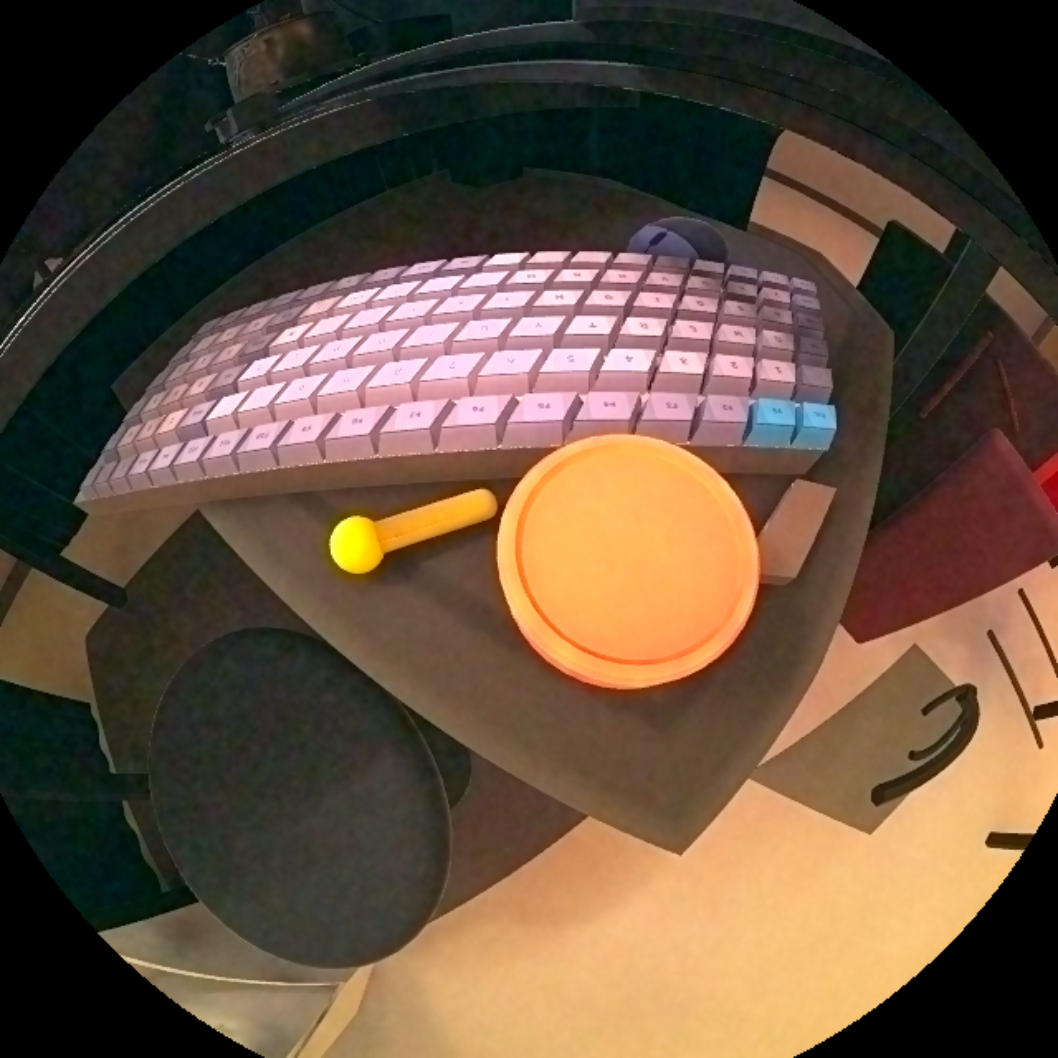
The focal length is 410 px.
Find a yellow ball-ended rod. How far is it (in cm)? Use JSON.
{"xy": [364, 551], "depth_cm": 10.8}
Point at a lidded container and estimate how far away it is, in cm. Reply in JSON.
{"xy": [630, 549], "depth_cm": 6.5}
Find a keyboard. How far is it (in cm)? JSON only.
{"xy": [381, 361], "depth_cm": 13.2}
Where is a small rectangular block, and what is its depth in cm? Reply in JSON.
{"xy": [784, 534], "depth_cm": 11.1}
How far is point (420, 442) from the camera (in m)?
0.115
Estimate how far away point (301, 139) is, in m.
0.101
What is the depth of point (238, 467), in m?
0.119
